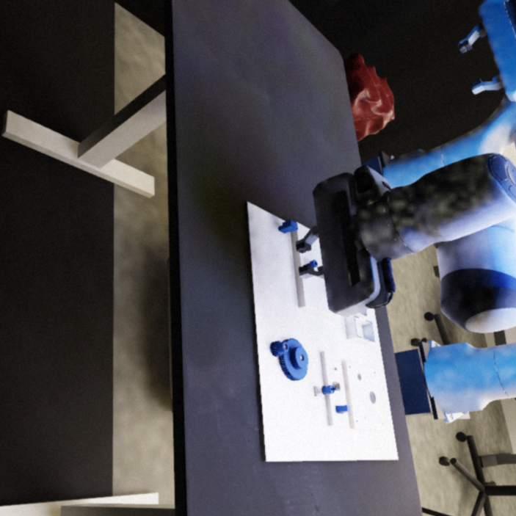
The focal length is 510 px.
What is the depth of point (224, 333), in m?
0.681
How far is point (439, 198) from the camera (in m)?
0.588
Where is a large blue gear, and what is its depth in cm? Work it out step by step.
Location: (297, 367)
Edges: (293, 338), (293, 380)
Size in pixels = 380 - 338 = 42 px
Actual size ≈ 6.3 cm
Depth = focal length * actual size / size in pixels = 510 * 6.3 / 42 = 76.5 cm
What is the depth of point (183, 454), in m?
0.576
